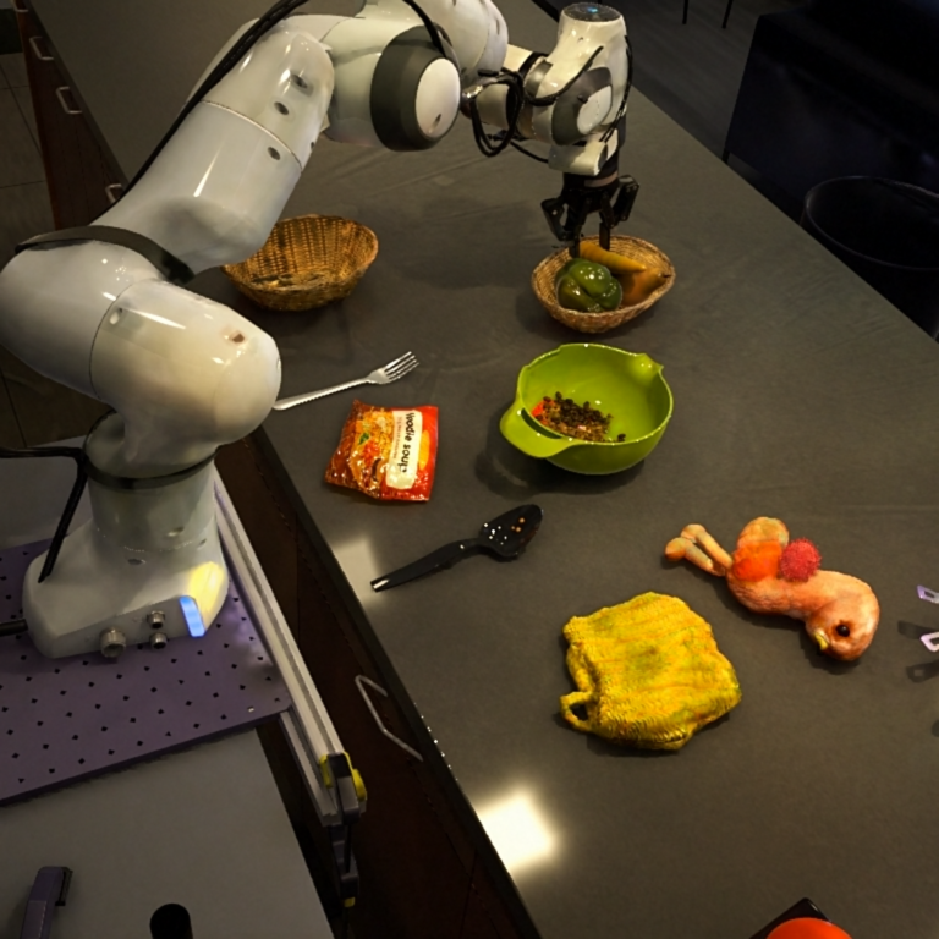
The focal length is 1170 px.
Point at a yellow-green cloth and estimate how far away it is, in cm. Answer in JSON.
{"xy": [651, 651], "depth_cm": 119.1}
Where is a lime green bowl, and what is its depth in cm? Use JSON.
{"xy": [641, 411], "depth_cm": 145.9}
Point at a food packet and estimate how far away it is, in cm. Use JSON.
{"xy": [369, 457], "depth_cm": 136.0}
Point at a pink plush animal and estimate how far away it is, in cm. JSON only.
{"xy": [758, 566], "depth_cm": 125.6}
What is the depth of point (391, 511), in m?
1.346
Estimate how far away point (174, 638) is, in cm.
112.0
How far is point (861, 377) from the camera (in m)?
1.612
